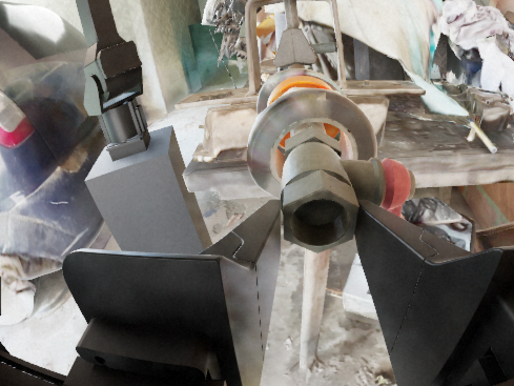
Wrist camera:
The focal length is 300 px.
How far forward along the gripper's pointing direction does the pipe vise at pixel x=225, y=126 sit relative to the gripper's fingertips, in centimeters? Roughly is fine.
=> 22 cm.
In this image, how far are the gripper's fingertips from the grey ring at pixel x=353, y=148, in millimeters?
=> 71 mm.
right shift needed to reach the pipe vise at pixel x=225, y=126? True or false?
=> False.
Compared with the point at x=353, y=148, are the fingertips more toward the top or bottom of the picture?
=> Bottom.
